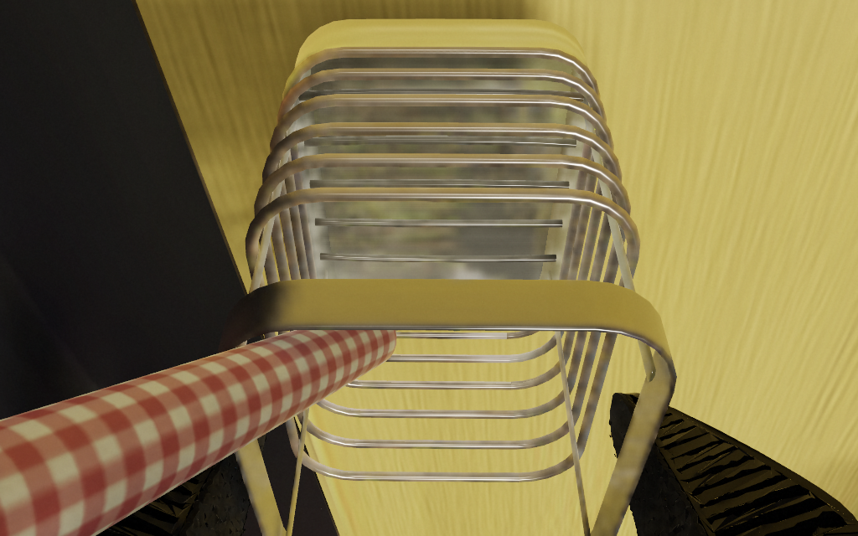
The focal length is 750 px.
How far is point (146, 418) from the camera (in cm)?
8.1
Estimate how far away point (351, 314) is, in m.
0.112
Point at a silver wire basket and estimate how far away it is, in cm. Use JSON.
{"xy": [390, 219], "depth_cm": 22.2}
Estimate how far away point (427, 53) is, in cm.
16.8
